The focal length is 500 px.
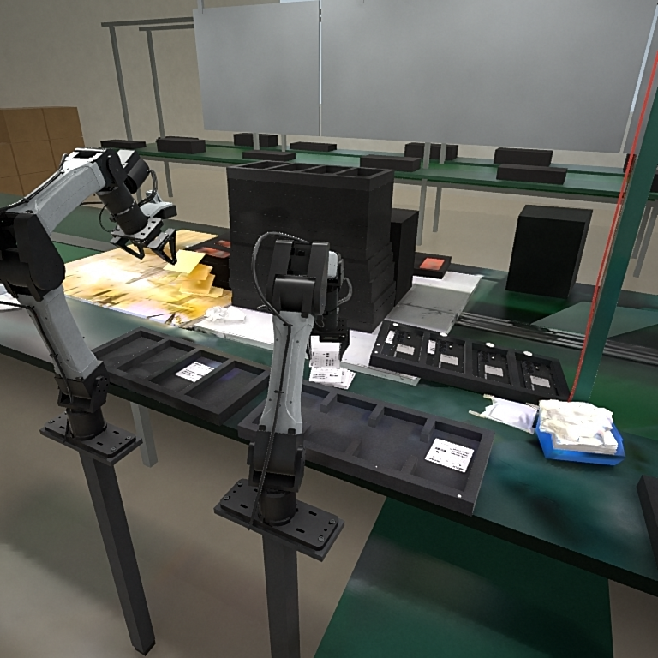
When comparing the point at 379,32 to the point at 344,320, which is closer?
the point at 379,32

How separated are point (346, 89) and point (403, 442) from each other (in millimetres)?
749

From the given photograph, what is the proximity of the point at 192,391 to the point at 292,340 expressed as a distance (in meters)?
0.456

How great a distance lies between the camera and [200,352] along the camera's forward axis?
1.326m

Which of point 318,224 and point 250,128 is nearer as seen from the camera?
point 250,128

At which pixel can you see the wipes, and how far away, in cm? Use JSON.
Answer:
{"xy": [587, 423], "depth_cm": 98.9}

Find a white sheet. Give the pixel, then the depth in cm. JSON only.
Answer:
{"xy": [510, 409], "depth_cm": 113.5}

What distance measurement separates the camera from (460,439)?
1027 millimetres

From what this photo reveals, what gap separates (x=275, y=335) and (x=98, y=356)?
0.735 m

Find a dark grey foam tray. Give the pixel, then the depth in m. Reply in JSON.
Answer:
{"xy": [399, 432], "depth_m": 1.049}

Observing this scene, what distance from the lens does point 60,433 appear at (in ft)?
3.309

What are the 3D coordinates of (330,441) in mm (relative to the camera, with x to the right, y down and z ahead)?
(3, 232, 1020)

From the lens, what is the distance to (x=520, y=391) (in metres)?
1.174

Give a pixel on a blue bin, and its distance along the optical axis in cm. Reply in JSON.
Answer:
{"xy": [613, 460], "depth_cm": 94.9}

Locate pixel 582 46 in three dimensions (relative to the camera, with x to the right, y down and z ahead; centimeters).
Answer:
(42.7, -47.7, 83.8)

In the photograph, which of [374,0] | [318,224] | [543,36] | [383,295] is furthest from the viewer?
[383,295]

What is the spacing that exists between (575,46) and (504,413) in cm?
72.5

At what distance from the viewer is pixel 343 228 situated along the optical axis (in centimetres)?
136.2

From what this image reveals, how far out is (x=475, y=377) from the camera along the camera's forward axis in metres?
1.201

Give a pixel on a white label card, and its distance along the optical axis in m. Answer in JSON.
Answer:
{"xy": [333, 360], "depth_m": 1.207}

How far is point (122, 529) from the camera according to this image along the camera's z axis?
113.8 cm

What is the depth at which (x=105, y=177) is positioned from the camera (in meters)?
0.926
